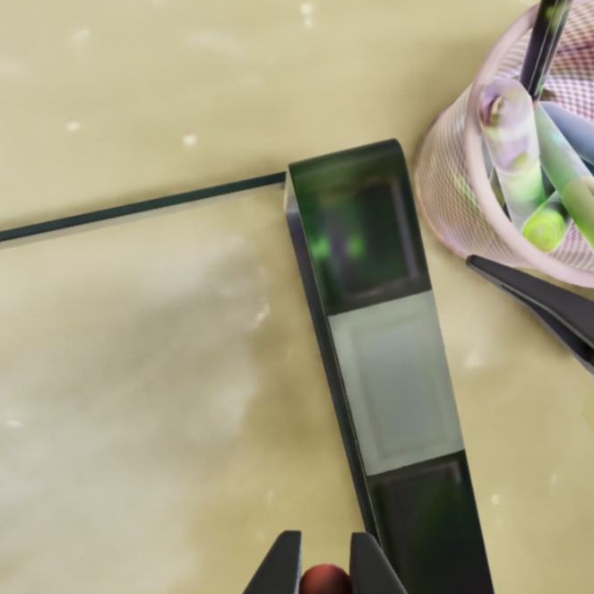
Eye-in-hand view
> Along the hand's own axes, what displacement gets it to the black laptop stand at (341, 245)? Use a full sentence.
From the current fingertip position, the black laptop stand is reached by moving 0.1 inches to the right, 1.3 inches up and 2.3 inches forward.
